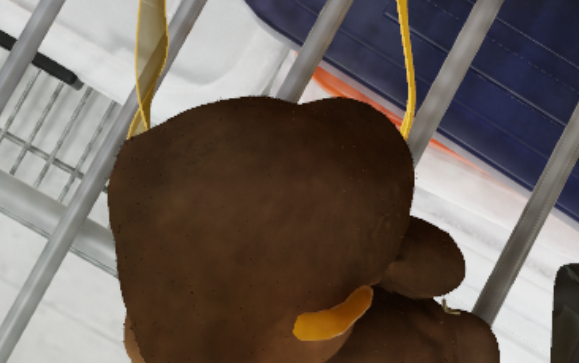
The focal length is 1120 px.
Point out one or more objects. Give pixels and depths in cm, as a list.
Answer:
- brown toy [318,252]: 12.9 cm

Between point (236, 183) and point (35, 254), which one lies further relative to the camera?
point (35, 254)

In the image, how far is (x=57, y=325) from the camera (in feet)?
2.969

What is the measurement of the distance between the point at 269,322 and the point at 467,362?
31 mm

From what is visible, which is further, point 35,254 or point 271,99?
point 35,254

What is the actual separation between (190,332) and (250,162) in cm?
2.1

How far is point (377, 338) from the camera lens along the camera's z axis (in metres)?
0.139

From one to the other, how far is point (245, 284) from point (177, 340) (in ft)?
0.036

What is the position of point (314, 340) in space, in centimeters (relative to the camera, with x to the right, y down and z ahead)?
(0.3, 1.8, 12.9)

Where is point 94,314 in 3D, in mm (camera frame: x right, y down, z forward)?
(-158, 107, 904)

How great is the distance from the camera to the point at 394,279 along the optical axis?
0.464 ft

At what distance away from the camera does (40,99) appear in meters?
0.929

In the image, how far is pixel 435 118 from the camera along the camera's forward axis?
0.543ft

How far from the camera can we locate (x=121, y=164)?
0.436 ft

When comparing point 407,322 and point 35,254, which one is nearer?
point 407,322

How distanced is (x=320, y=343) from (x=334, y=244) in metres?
0.012

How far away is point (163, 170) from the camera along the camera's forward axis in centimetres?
12.8

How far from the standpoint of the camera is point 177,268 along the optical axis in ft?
0.426
